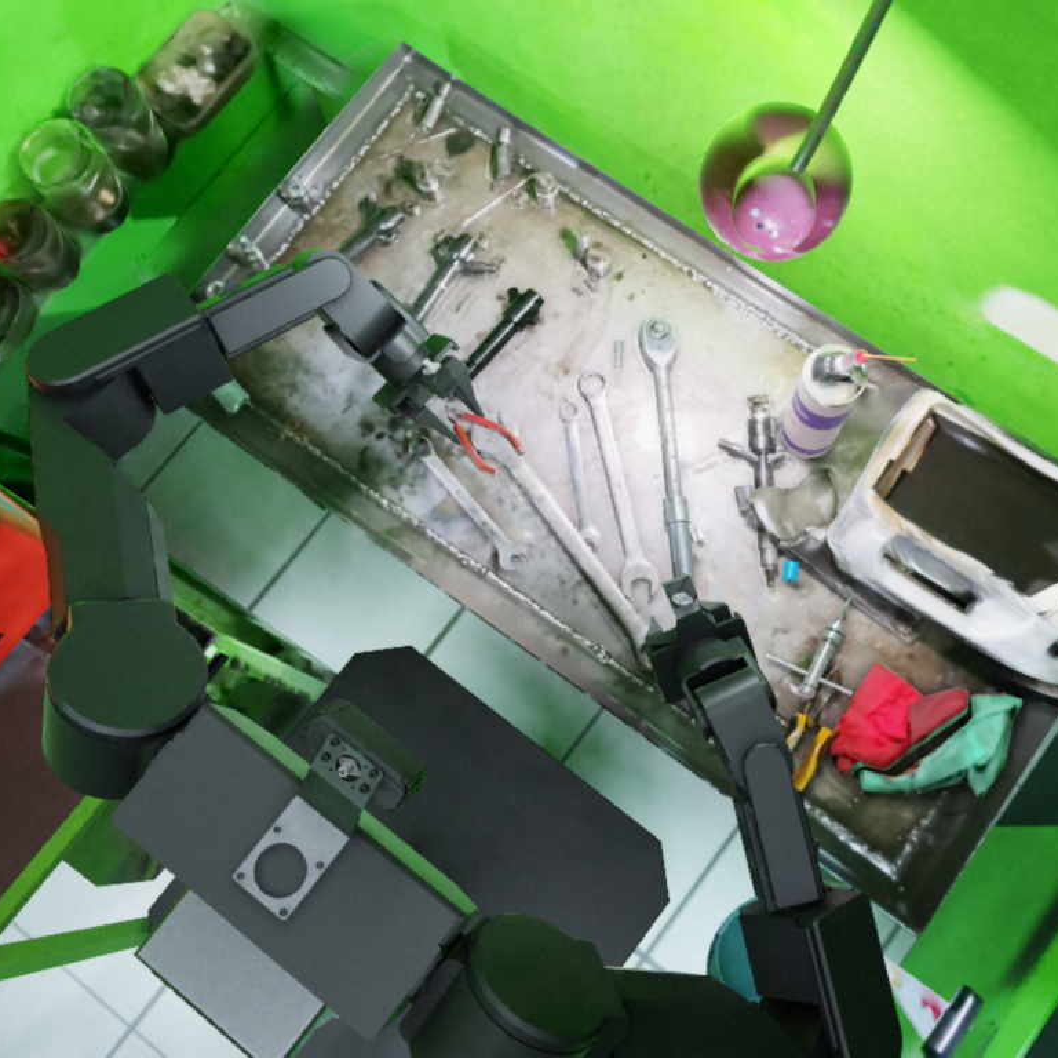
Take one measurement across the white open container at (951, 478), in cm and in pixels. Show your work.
Physical span ≈ 21.6 cm
Edge pixels: (943, 629), (1047, 460)
Span in pixels = √((1047 - 943)² + (629 - 460)²) = 198 px
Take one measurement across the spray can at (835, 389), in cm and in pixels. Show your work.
Physical span ≈ 6.9 cm
Edge pixels: (806, 360), (853, 406)
Span in pixels = √((853 - 806)² + (406 - 360)²) = 66 px
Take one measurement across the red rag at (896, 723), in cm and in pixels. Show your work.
Physical span ≈ 9.3 cm
Edge pixels: (865, 679), (915, 749)
Span in pixels = √((915 - 865)² + (749 - 679)²) = 86 px
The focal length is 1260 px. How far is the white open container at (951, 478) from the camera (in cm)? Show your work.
Distance = focal length × physical span / span in pixels = 1260 × 21.6 / 198 = 137.5 cm
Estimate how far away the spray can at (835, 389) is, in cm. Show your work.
Distance = focal length × physical span / span in pixels = 1260 × 6.9 / 66 = 131.7 cm
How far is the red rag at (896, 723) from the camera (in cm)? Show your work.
Distance = focal length × physical span / span in pixels = 1260 × 9.3 / 86 = 136.3 cm
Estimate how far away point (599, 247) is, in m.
1.53
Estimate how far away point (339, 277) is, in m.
1.28
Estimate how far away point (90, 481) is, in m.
1.12
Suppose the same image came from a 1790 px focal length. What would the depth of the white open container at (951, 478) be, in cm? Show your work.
Distance = focal length × physical span / span in pixels = 1790 × 21.6 / 198 = 195.3 cm
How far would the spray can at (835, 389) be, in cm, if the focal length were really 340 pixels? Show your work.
Distance = focal length × physical span / span in pixels = 340 × 6.9 / 66 = 35.5 cm
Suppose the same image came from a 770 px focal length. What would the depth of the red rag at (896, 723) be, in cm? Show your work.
Distance = focal length × physical span / span in pixels = 770 × 9.3 / 86 = 83.3 cm
